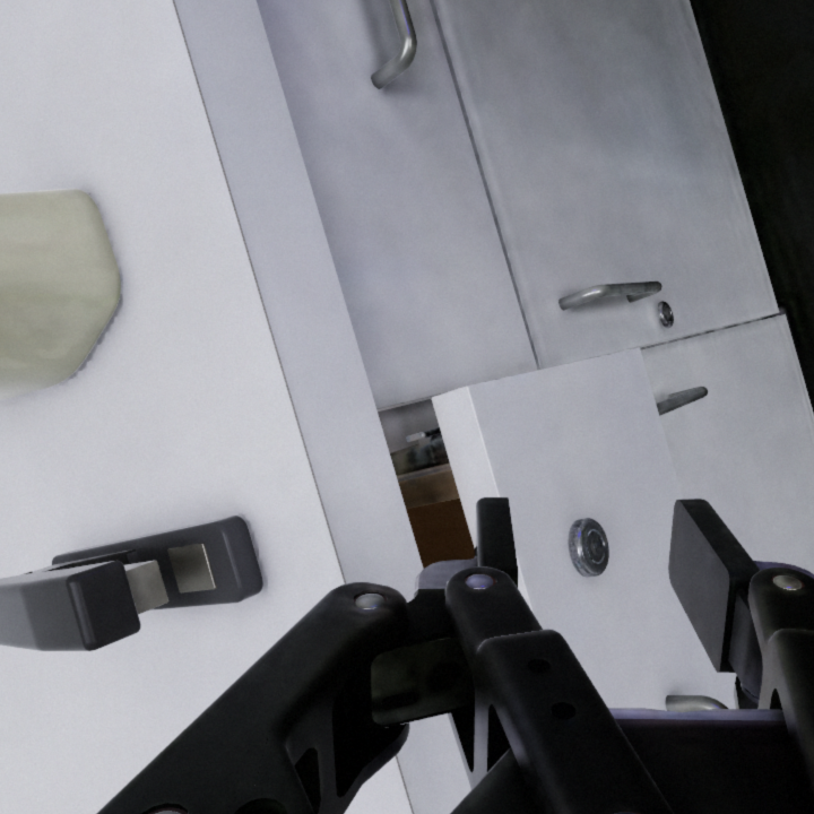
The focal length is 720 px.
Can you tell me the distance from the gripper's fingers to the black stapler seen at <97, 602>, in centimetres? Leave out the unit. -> 16.8
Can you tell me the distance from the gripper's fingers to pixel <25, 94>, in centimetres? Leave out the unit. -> 30.9
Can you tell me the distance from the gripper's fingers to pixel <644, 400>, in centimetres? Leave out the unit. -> 21.7
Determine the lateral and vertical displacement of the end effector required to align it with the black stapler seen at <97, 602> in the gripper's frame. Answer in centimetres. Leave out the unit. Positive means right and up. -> -15.0, -5.3
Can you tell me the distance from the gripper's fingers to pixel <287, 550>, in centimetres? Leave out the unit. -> 13.0
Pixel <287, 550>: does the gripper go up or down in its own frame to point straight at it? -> down
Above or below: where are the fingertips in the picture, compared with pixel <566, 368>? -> below
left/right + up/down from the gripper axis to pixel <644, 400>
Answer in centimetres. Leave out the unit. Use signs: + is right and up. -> 6.5, -2.8
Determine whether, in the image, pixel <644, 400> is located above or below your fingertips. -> above
